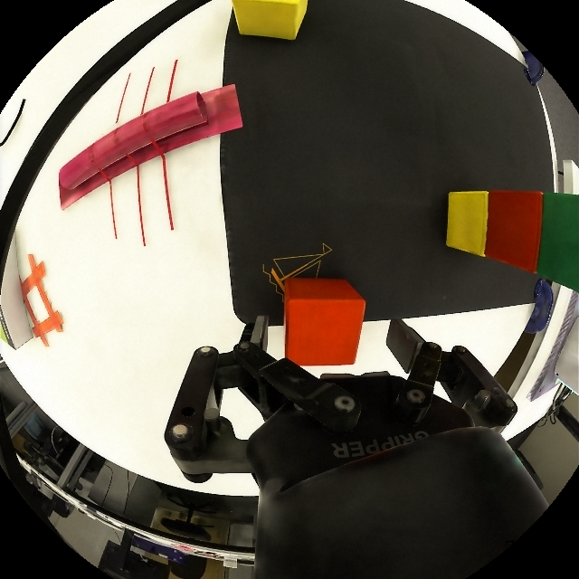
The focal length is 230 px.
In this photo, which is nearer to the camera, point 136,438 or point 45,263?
point 45,263

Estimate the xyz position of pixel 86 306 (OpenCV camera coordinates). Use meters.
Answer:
(-0.226, 0.019, 0.190)

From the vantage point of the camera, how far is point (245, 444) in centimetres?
6.3

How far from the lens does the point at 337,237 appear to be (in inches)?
6.93

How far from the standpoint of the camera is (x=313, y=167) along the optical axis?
0.520 feet

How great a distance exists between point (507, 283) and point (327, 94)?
28.0cm

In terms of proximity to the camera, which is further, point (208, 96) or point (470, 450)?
point (208, 96)

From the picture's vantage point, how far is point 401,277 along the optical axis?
18.8 cm

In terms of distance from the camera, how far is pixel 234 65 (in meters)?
0.125

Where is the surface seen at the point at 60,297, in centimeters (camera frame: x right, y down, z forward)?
(-27.8, 0.9, 18.5)

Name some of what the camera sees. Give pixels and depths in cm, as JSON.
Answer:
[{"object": "yellow cube", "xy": [462, 229], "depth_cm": 15.0}, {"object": "red cube", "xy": [325, 338], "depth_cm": 14.6}, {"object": "pink tube", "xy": [146, 138], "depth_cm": 12.7}, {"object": "blue clamp", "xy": [536, 317], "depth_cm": 20.8}]

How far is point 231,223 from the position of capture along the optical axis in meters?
0.170

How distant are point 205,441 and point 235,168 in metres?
0.170

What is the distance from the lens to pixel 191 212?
168 mm

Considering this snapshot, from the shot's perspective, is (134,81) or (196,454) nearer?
(196,454)

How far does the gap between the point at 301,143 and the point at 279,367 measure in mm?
155

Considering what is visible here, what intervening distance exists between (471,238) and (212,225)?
0.676 feet

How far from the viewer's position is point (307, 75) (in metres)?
0.131
